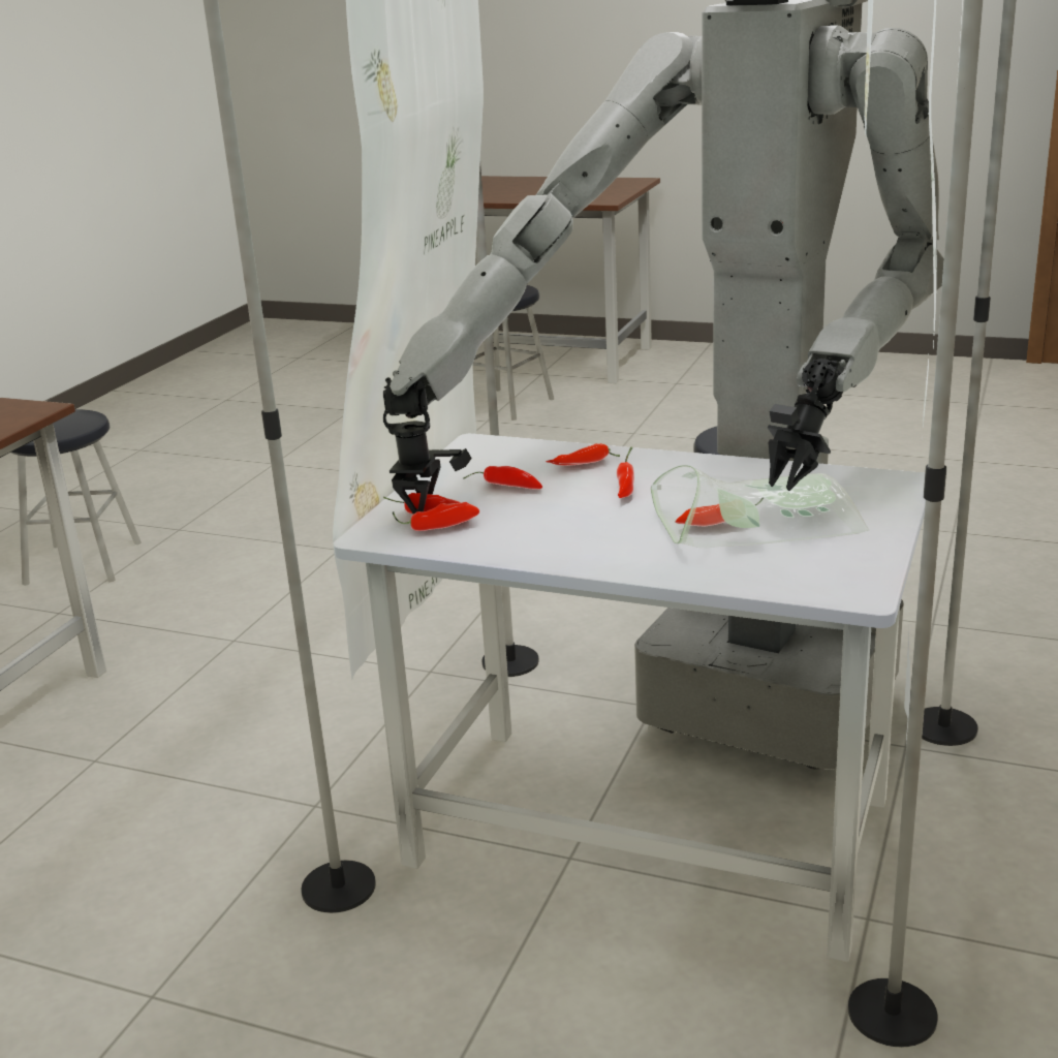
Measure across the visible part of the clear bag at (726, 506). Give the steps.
Actual size ≈ 36.4 cm
Edge pixels: (654, 506), (856, 506)
Size in the image = 856 - 654 = 202 px
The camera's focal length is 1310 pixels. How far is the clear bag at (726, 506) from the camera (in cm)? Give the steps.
Depth = focal length × actual size / size in the image = 1310 × 36.4 / 202 = 236.1 cm
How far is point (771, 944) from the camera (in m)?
2.440
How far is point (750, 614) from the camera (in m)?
2.176
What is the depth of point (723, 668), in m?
2.862
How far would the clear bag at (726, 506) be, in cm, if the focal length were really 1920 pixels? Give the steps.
Depth = focal length × actual size / size in the image = 1920 × 36.4 / 202 = 346.0 cm
